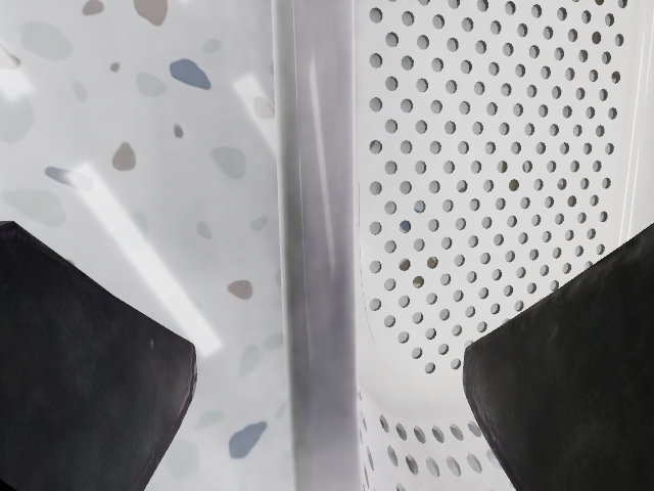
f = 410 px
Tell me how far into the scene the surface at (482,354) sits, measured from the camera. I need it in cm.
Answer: The surface at (482,354) sits about 9.0 cm away.
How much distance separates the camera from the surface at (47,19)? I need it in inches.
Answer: About 5.5 in.
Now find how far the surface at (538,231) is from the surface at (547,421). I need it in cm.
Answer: Around 16.1 cm, point to point.
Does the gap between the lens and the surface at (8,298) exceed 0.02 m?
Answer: Yep
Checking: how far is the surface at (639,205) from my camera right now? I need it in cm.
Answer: Maybe 21.5 cm.
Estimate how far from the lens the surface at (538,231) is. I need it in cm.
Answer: Approximately 20.4 cm.
